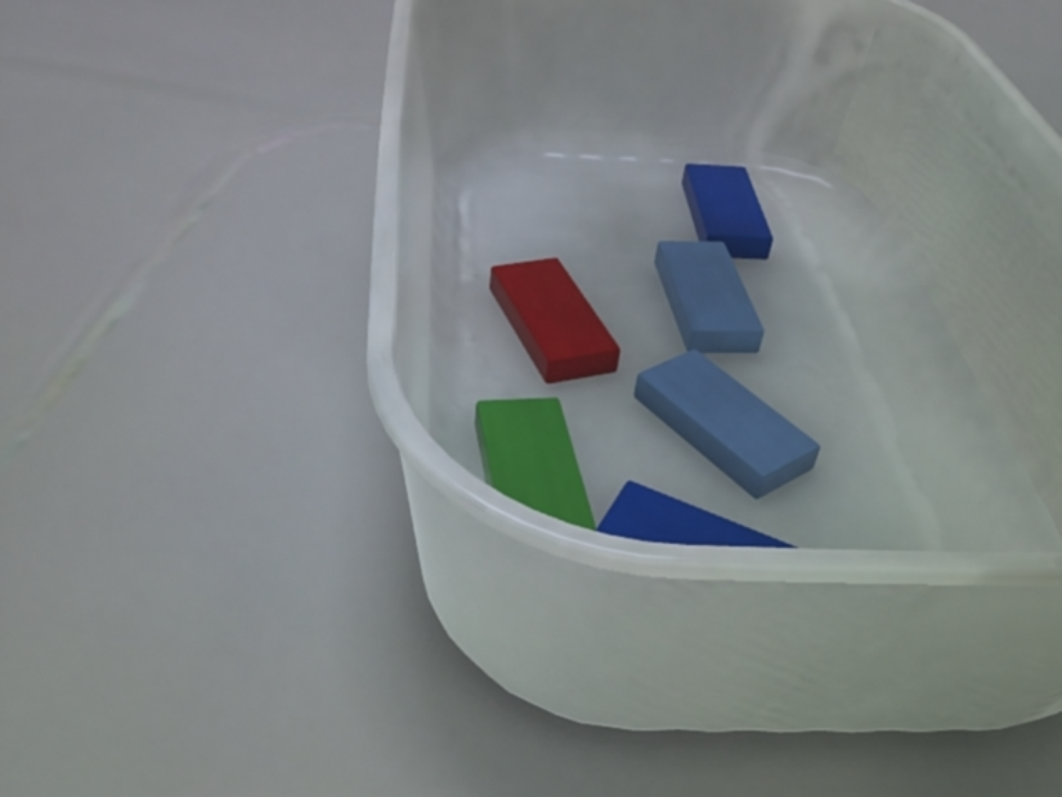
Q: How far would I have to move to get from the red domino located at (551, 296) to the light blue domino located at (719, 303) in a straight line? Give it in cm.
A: 4.5
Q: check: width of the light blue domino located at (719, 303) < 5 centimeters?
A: Yes
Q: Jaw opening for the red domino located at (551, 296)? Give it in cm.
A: 2.1
